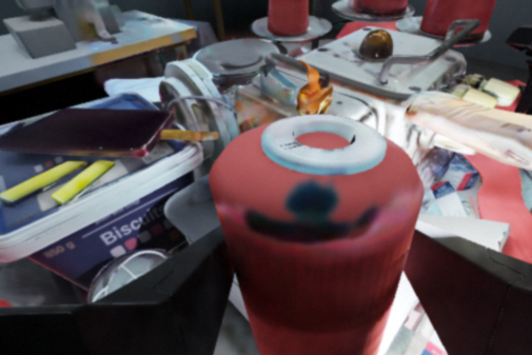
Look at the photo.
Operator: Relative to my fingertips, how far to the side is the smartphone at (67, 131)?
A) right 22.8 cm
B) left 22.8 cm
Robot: B)
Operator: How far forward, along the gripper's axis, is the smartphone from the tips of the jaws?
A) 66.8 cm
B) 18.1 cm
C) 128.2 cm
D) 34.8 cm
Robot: B)
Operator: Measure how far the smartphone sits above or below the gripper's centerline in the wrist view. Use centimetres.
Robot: Up 0.7 cm.
